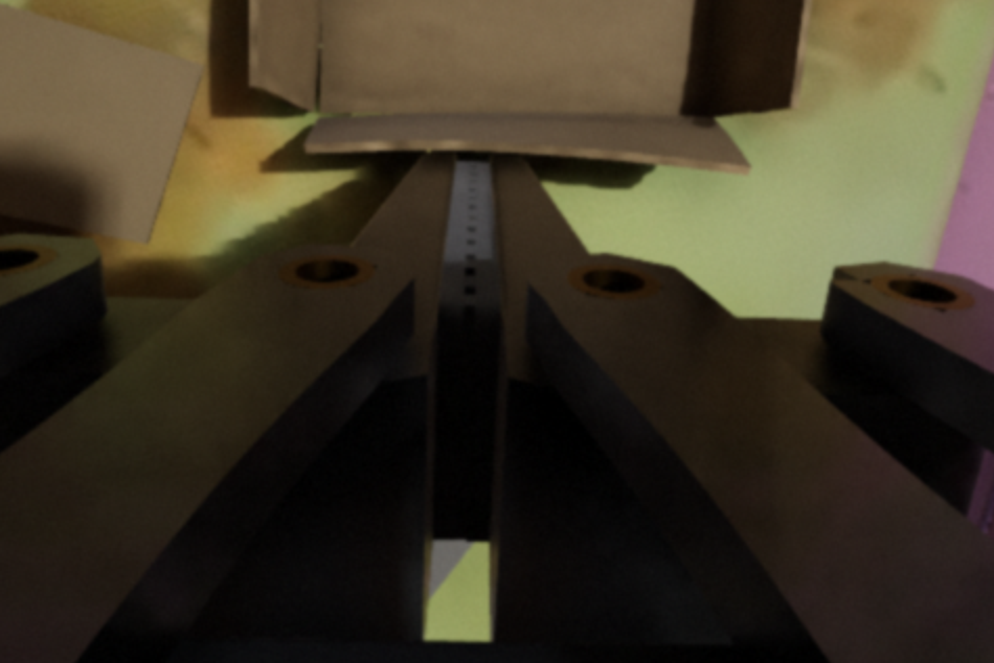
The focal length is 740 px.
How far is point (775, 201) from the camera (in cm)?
12.8
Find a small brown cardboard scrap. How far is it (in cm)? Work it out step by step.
Pixel: (26, 141)
Endpoints: (48, 223), (96, 33)
Span in the image = sqrt((96 - 48)^2 + (223 - 33)^2) = 196 px
Physical span: about 3.2 cm
Depth = focal length * physical span / span in the image = 740 * 3.2 / 196 = 12.1 cm
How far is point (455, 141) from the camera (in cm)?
10.1
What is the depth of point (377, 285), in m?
0.045
